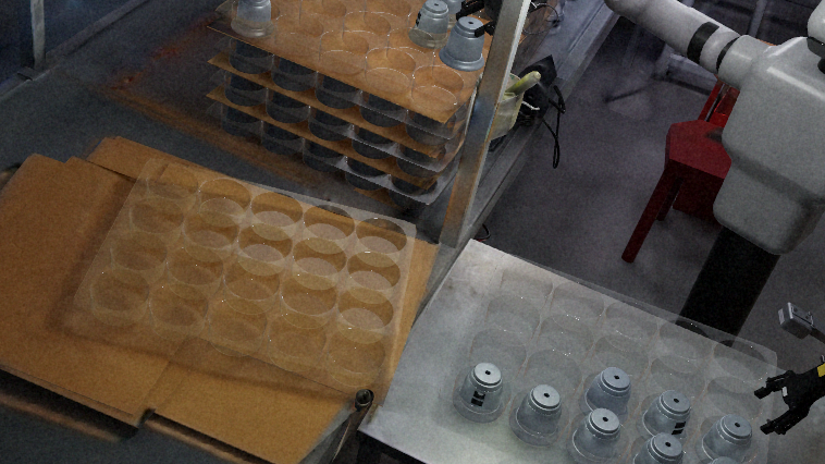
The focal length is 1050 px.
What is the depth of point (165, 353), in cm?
179.2
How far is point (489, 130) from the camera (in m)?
1.955
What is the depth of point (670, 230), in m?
3.609
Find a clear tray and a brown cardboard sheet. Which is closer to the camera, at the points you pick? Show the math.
Clear tray: at (196, 265), depth ≈ 196.0 cm
Brown cardboard sheet: at (275, 435), depth ≈ 170.9 cm
Compare the depths: 170.9 < 196.0
Closer to the camera: brown cardboard sheet
